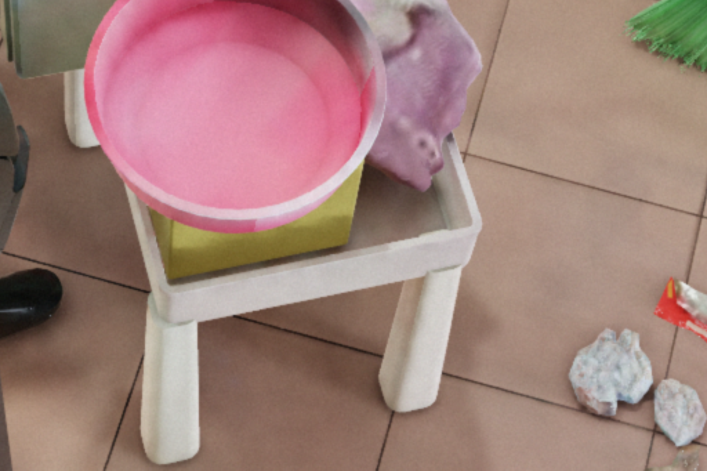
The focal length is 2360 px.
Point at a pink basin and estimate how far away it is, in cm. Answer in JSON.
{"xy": [209, 68], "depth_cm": 230.6}
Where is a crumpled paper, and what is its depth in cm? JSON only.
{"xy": [616, 370], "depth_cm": 275.0}
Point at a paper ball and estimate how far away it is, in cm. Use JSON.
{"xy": [682, 428], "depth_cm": 274.0}
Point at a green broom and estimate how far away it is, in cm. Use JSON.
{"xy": [696, 13], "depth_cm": 292.1}
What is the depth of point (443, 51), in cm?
243.0
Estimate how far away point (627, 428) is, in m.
2.757
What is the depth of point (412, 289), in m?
2.512
